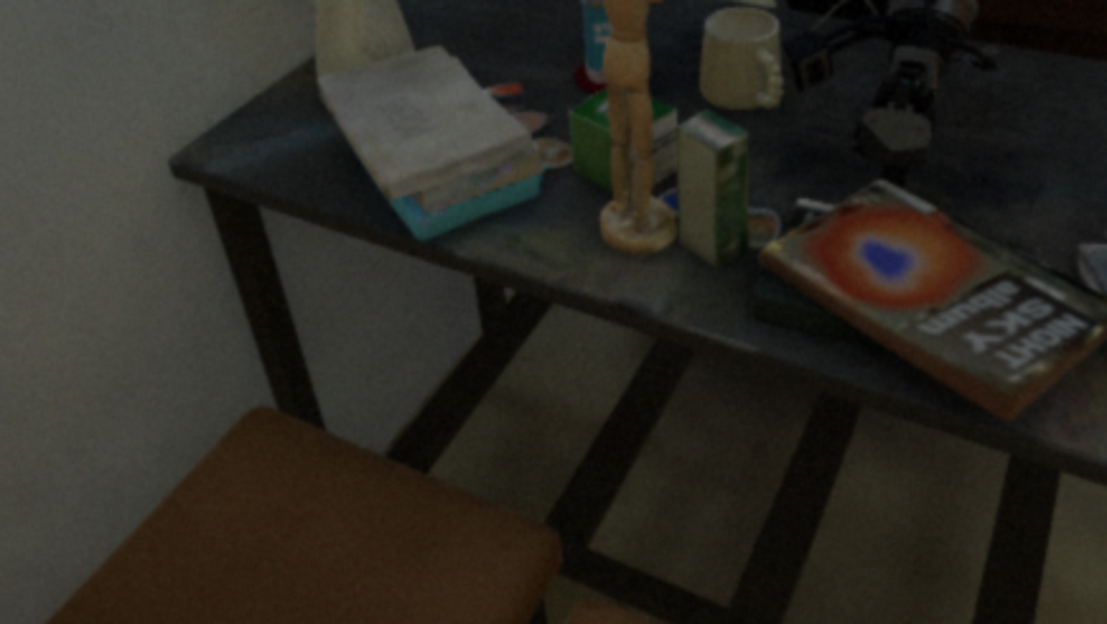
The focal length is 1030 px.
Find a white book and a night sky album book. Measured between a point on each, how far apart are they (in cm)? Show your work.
White book: at (423, 103), depth ~ 107.6 cm
Night sky album book: at (917, 273), depth ~ 84.5 cm
Offset across the image ~ 45.6 cm
Depth offset = 107.6 - 84.5 = 23.1 cm
Total distance = sqrt(offset across the image**2 + depth offset**2) = sqrt(45.6**2 + 23.1**2) = 51.1 cm
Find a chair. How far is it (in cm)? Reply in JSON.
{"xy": [278, 571], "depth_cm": 107.4}
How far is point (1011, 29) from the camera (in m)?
2.621
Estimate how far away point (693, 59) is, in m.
1.256
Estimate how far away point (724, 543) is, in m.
1.560
